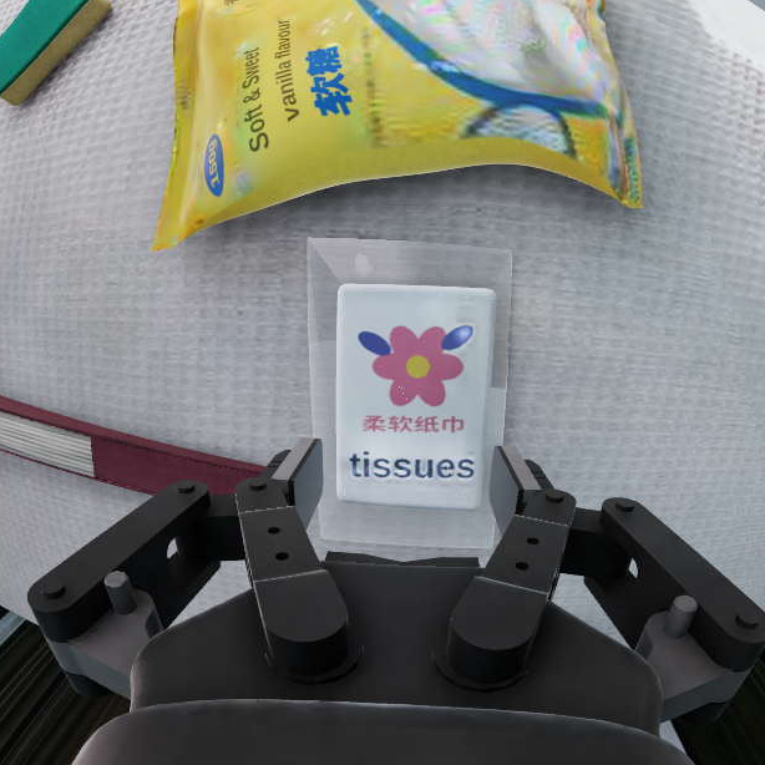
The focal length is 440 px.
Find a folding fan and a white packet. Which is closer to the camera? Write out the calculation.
Folding fan: at (125, 459), depth ≈ 21.9 cm
White packet: at (437, 351), depth ≈ 19.1 cm
Compare the depths: 19.1 < 21.9
Answer: white packet
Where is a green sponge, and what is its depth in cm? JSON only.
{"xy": [72, 15], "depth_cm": 14.8}
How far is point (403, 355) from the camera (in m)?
0.192
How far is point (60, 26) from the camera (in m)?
0.148
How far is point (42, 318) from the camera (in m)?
0.214
